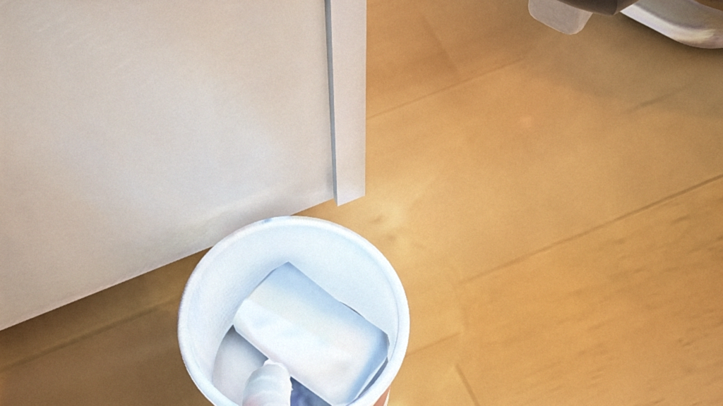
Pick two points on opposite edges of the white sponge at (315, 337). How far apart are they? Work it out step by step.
True size ~ 9.0 cm
Endpoints: (252, 290), (371, 379)
Size in the image = sqrt((371 - 252)**2 + (379 - 290)**2) = 149 px
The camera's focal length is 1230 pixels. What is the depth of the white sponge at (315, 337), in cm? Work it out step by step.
Distance from the camera = focal length * true size / size in the image = 1230 * 9.0 / 149 = 74.3 cm
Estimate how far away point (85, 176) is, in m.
0.624
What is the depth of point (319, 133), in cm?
68.7
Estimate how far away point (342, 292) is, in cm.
76.4
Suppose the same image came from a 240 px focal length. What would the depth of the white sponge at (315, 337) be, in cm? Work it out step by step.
Distance from the camera = focal length * true size / size in the image = 240 * 9.0 / 149 = 14.5 cm
